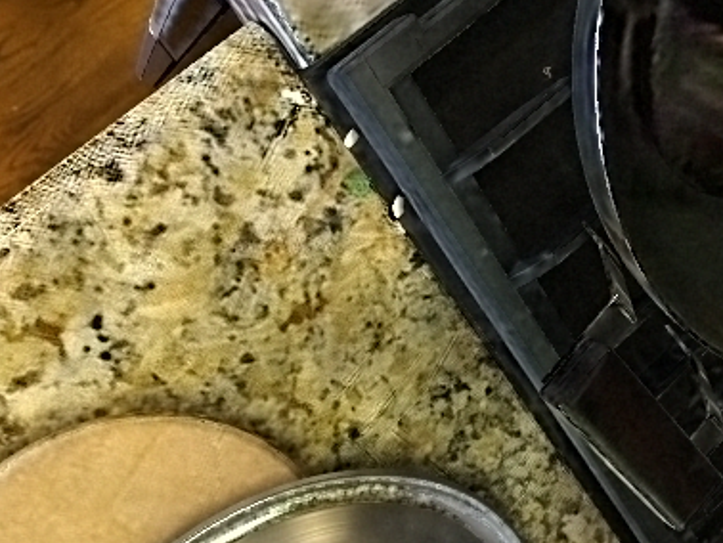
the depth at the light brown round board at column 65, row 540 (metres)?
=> 0.278 m
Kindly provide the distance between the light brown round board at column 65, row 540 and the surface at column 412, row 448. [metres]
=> 0.161 m
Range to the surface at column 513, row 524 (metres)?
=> 0.369 m
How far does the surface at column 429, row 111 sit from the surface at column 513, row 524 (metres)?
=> 0.233 m
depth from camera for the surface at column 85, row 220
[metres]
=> 0.267 m
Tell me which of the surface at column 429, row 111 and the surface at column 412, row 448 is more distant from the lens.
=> The surface at column 412, row 448
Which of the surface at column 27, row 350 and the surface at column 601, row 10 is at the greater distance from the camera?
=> The surface at column 27, row 350
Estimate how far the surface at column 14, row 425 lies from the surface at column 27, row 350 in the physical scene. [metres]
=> 0.032 m
